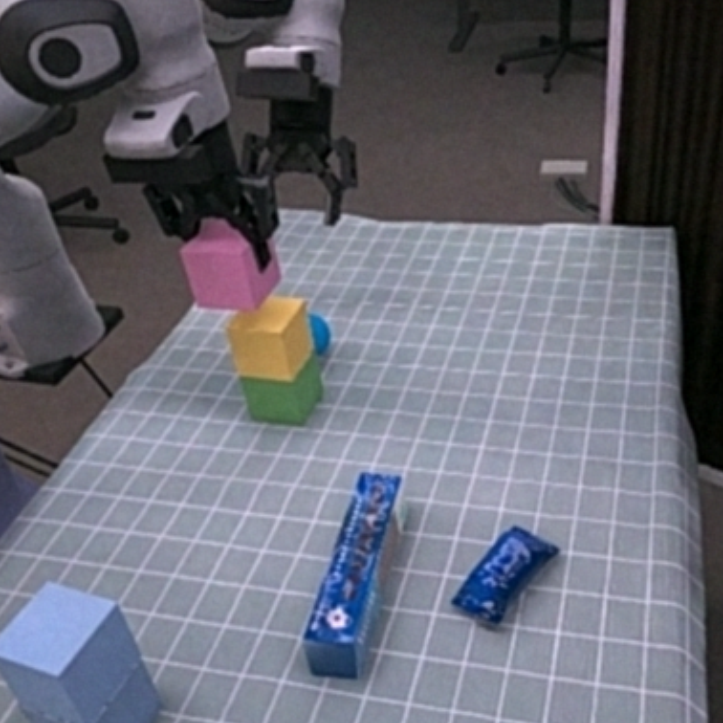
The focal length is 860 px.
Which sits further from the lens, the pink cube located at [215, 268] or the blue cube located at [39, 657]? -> the pink cube
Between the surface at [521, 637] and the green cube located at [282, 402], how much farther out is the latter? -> 10.8in
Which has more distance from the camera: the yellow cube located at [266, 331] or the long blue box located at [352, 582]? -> the yellow cube
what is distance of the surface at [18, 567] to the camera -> 36.8in
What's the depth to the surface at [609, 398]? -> 40.5in
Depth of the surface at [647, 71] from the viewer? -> 49.6in
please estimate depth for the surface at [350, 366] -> 45.5in
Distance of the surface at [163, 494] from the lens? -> 39.2in
